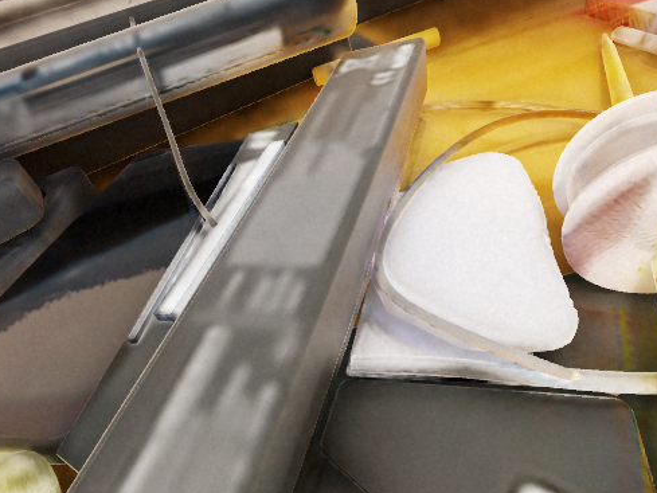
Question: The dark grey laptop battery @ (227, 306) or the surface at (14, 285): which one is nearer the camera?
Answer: dark grey laptop battery @ (227, 306)

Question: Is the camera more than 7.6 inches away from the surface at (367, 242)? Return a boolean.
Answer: false

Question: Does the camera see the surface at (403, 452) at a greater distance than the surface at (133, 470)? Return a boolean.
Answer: true

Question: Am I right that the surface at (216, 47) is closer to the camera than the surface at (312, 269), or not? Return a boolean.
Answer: false

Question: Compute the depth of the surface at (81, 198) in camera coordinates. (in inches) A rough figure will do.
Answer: 8

